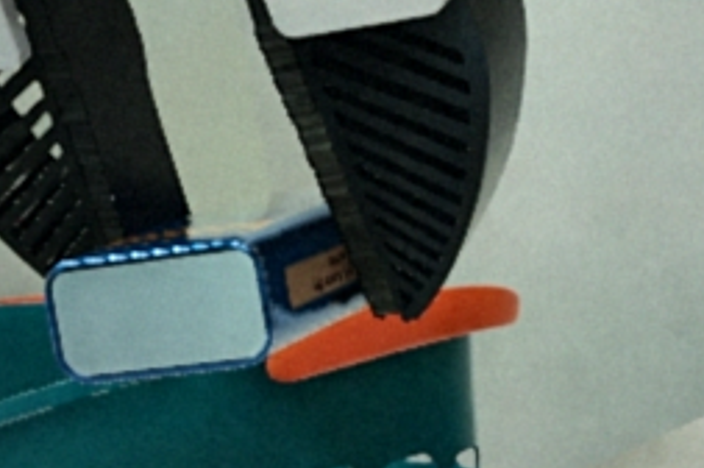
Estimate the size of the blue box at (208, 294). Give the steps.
True span ≈ 5.0 cm
Opposite edges: (53, 346), (344, 249)
Span in the image = √((344 − 53)² + (346 − 249)²) = 307 px
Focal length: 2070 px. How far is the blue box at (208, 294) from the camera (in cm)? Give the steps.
Distance from the camera = focal length × true span / span in the image = 2070 × 5.0 / 307 = 33.7 cm
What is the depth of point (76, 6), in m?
0.35
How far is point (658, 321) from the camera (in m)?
0.78
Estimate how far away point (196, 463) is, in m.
0.56
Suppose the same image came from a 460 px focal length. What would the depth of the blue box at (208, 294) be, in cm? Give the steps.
Distance from the camera = focal length × true span / span in the image = 460 × 5.0 / 307 = 7.5 cm
